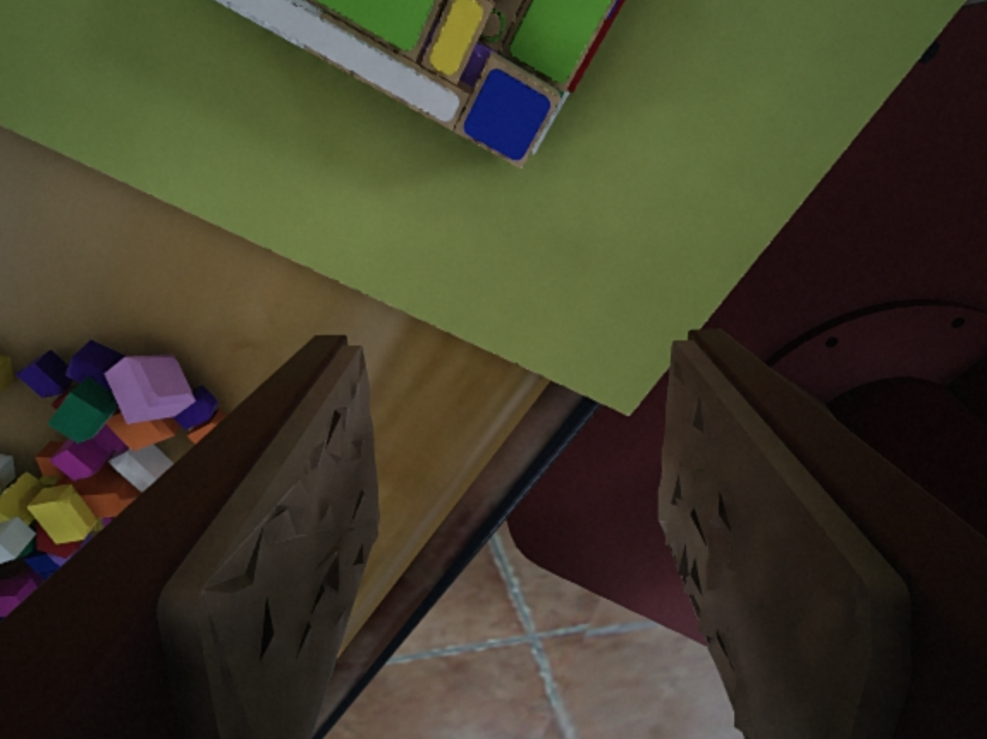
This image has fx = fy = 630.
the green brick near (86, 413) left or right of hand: Left.
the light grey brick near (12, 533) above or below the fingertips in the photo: Below.
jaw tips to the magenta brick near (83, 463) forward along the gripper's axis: 10.4 centimeters.
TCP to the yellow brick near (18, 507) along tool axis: 10.4 centimeters.
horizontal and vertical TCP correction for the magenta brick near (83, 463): Left 12.9 centimeters and down 6.4 centimeters.
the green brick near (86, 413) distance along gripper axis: 9.7 centimeters.
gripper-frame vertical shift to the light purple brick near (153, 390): Down 3.7 centimeters.
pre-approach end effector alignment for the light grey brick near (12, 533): Left 14.9 centimeters and down 8.3 centimeters.
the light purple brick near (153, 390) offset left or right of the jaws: Left 9.9 centimeters.
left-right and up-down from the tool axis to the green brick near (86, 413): Left 11.9 centimeters and down 4.4 centimeters.
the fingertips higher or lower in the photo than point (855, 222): Lower.
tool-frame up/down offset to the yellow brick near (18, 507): Down 7.9 centimeters.
